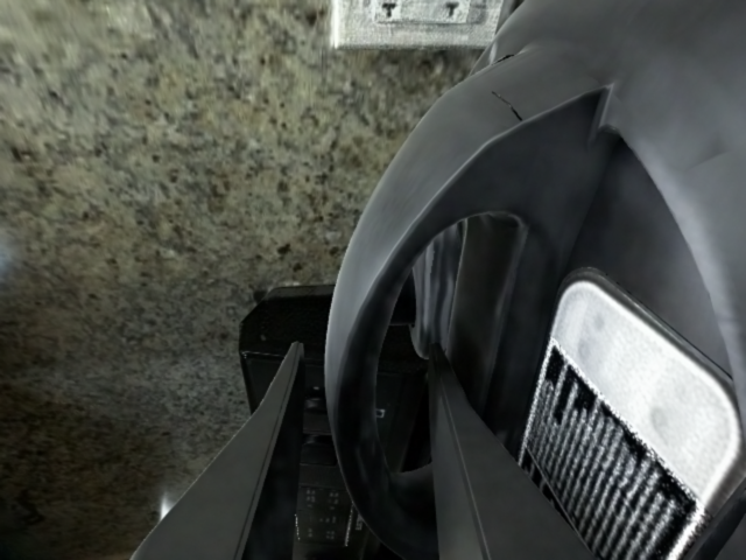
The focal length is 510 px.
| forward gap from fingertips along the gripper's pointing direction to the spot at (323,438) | 23.7 cm |
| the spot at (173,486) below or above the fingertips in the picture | below |
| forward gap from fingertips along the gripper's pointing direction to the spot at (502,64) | 0.8 cm |
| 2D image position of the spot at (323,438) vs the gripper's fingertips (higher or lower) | lower |
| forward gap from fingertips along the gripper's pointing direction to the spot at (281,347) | 22.2 cm |
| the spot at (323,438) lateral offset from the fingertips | left 4.7 cm |
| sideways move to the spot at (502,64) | right 3.3 cm |
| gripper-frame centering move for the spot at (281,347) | left 7.5 cm, down 16.3 cm |
